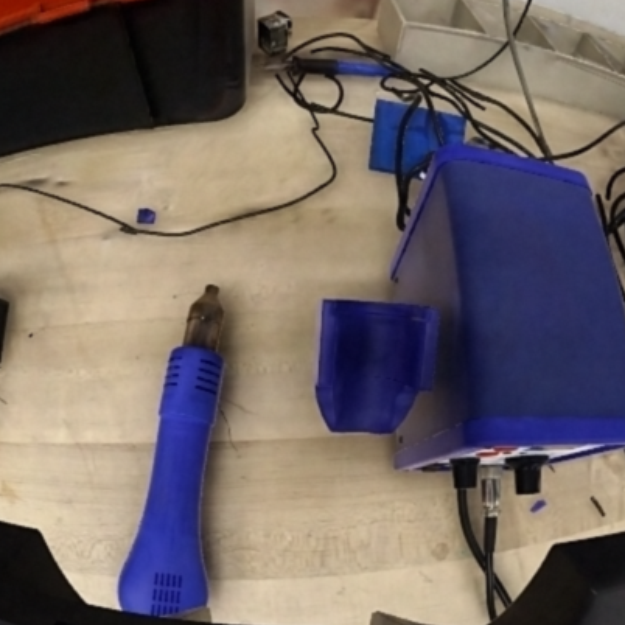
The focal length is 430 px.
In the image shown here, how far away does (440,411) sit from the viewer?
0.628 feet

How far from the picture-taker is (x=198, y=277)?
1.053 feet

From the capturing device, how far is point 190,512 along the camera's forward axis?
223mm

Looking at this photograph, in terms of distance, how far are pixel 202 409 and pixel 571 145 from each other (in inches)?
19.14

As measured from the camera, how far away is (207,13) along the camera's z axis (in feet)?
0.92

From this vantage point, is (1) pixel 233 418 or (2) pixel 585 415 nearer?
(2) pixel 585 415

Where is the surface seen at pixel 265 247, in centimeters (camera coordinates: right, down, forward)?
(-3.7, -5.1, 33.5)

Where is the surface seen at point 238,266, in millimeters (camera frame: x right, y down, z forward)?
(-56, -35, 326)

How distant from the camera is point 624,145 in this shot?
0.45 metres

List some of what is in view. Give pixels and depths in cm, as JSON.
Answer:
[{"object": "blue soldering station", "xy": [460, 339], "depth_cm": 17.5}, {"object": "blue hot air gun", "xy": [168, 571], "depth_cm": 20.1}]

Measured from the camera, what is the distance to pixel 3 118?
0.33m

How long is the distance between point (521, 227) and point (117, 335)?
0.896 feet

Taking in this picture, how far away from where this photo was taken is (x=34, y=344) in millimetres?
292

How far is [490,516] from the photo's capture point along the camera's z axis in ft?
0.75

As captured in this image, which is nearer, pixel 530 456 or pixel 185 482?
pixel 530 456

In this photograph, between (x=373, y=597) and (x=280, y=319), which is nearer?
(x=373, y=597)

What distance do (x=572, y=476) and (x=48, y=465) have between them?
0.39 metres

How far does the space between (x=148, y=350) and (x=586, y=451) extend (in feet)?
0.94
